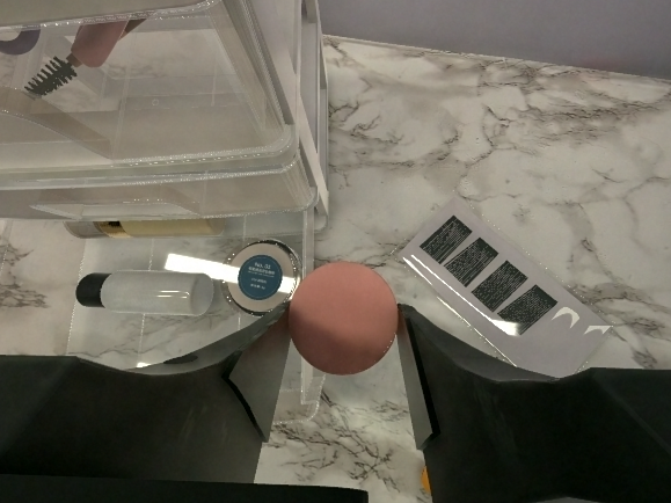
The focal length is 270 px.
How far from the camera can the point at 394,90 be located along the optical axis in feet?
0.872

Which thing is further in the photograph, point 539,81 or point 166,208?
point 539,81

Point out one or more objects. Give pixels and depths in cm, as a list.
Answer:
- translucent cosmetic container (121,284): 21.0 cm
- pink round compact (340,321): 13.5 cm

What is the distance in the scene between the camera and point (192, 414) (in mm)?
63

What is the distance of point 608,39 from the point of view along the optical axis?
0.228 m

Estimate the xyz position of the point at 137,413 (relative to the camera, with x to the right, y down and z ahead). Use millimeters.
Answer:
(-33, 27, 47)

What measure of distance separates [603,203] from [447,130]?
155 mm

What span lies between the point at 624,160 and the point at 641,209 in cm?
4.8

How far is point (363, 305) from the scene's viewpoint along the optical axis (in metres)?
0.136

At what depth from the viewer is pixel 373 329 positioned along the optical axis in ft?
0.432

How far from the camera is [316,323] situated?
13.6cm

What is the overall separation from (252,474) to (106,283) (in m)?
0.188

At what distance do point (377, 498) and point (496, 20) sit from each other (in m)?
0.419

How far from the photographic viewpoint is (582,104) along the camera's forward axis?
248 mm

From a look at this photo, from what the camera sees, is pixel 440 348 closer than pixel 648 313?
Yes

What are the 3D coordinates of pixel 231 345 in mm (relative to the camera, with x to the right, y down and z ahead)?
(-33, 30, 89)

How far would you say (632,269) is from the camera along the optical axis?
221mm
